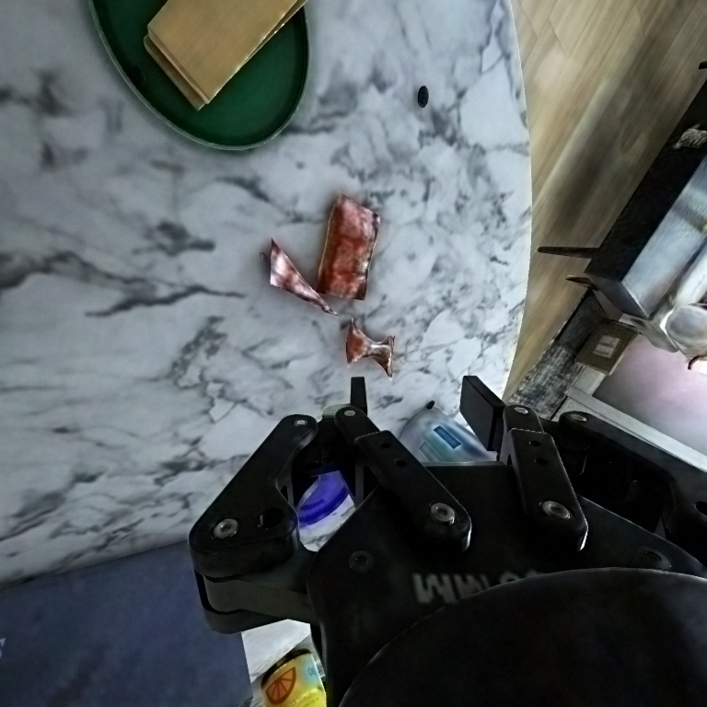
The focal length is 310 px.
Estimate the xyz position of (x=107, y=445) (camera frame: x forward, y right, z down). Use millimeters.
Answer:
(197, -155, 58)

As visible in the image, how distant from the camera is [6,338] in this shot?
0.151 m

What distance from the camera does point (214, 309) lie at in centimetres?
19.2

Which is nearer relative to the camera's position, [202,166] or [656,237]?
[202,166]

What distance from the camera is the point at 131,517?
0.753ft

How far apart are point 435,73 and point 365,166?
7.0cm

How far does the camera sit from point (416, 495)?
0.245 feet

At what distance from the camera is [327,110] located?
0.569ft

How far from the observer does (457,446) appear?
299mm

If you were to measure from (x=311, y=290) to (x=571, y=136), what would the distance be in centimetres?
168.6

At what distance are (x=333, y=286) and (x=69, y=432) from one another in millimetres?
182

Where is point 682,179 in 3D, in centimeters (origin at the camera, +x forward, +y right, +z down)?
(109.9, 115.6, -61.0)

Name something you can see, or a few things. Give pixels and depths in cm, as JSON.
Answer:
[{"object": "reddish wrapper", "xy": [344, 252], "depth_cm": 20.7}]

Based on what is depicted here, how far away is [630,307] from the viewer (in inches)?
57.39

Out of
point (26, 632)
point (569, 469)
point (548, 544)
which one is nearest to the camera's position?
point (548, 544)

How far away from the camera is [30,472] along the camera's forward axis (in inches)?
7.19

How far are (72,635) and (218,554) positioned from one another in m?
0.230

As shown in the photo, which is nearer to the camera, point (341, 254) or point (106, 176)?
point (106, 176)
